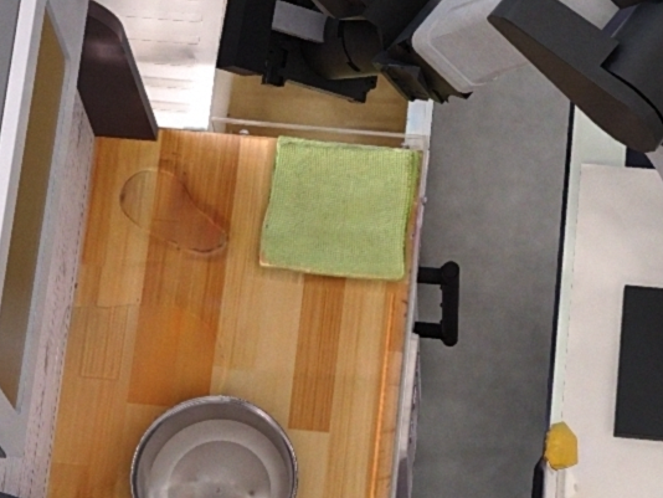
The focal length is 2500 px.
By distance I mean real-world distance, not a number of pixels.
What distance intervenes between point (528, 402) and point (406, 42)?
75.0 cm

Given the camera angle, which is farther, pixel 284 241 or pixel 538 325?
pixel 538 325

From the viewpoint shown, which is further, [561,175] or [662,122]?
[561,175]

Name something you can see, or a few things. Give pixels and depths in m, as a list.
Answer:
- microwave door (11,268): 1.385 m
- green cloth (366,222): 1.835 m
- silver metal container (219,470): 1.790 m

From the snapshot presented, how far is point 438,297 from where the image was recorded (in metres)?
2.377

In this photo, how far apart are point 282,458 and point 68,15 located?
43.7cm

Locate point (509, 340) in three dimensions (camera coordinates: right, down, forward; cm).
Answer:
(16.8, 8.7, 236.1)

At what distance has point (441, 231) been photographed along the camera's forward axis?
2.397 meters

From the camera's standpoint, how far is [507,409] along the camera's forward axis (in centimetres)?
234.1

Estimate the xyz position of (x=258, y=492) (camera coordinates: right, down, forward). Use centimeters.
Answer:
(-5.2, 17.3, 178.4)

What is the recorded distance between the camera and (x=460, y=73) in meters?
1.647

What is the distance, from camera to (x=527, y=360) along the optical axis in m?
2.355

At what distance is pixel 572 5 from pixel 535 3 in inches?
1.76

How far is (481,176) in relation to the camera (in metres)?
2.413

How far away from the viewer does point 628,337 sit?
1792 mm

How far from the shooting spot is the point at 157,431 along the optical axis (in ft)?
5.780

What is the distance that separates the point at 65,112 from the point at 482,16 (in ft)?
0.880

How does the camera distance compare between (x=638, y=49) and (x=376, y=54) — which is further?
(x=376, y=54)
